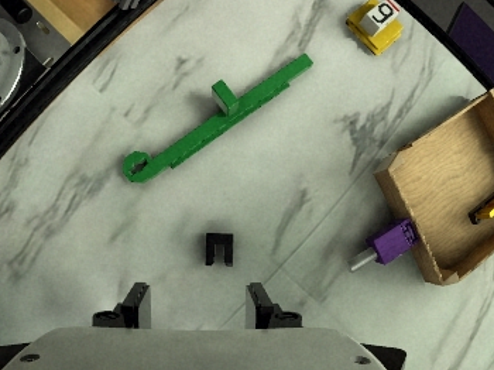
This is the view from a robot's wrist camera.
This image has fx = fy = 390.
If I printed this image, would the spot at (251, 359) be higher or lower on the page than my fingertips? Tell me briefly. The spot at (251, 359) is lower in the image.
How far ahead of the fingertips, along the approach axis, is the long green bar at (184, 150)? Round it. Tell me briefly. Close to 6 in.
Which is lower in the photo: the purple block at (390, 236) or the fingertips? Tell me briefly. In the photo, the fingertips appear lower than the purple block at (390, 236).
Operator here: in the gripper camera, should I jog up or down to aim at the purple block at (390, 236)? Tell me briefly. That's a move up.
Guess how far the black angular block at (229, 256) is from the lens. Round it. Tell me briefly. Depth: 13 in.
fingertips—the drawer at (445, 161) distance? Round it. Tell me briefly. 12 in, roughly.
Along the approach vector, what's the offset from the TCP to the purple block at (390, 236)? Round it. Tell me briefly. The purple block at (390, 236): 5 in.
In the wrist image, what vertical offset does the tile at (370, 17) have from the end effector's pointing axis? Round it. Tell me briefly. Jog 9 in up.
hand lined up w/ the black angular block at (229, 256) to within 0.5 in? no
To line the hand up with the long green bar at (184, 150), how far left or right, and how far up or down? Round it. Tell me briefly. Approximately 1 in left and 4 in up.
